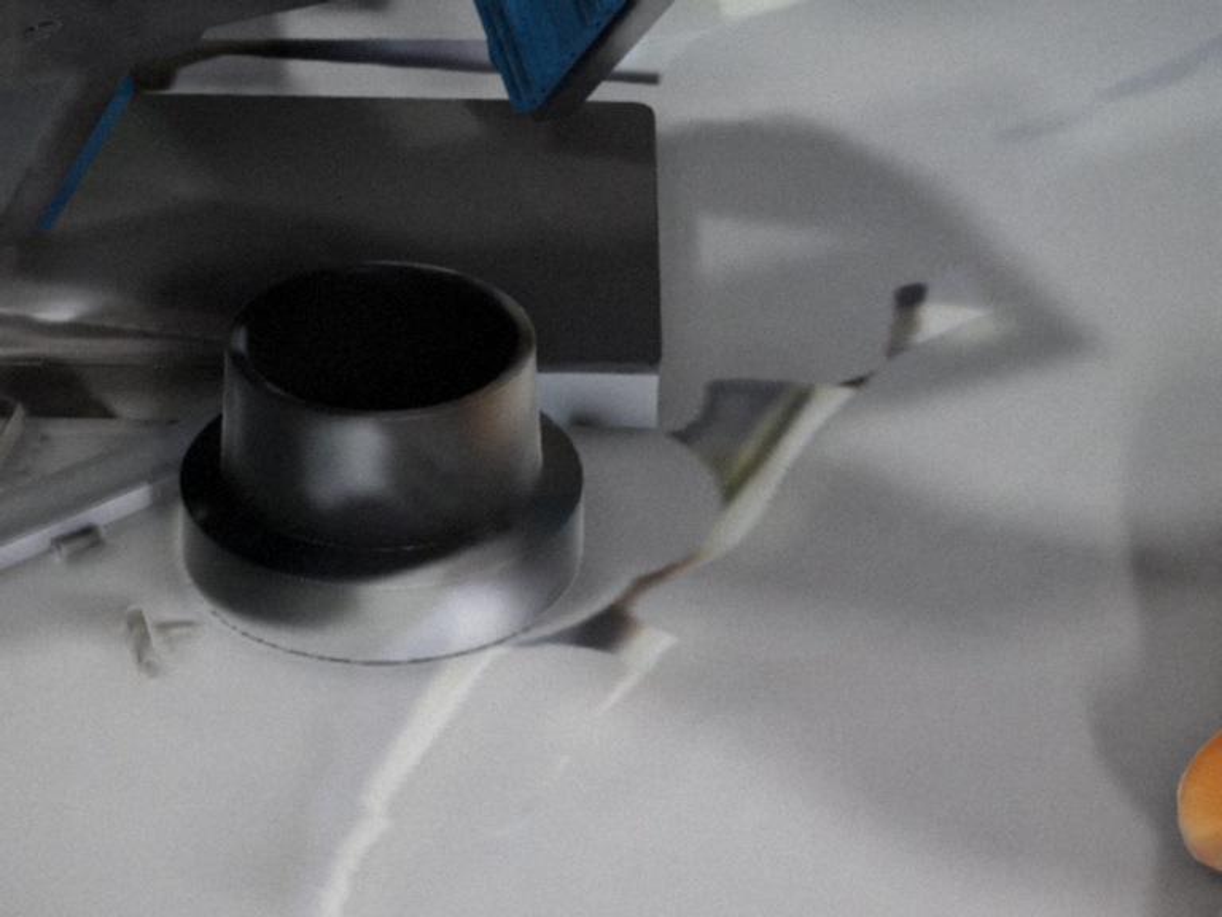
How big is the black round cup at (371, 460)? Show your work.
Physical size ≈ 4.7 cm
Opposite edges: (183, 460), (580, 460)
Size in pixels = 580 - 183 = 397 px
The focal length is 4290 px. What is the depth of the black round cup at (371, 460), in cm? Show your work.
Distance from the camera = focal length · physical size / size in pixels = 4290 · 4.7 / 397 = 50.8 cm
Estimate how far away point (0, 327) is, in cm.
53.6
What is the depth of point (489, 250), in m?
0.555
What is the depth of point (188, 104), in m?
0.587
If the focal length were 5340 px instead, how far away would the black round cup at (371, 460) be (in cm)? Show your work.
Distance from the camera = focal length · physical size / size in pixels = 5340 · 4.7 / 397 = 63.2 cm
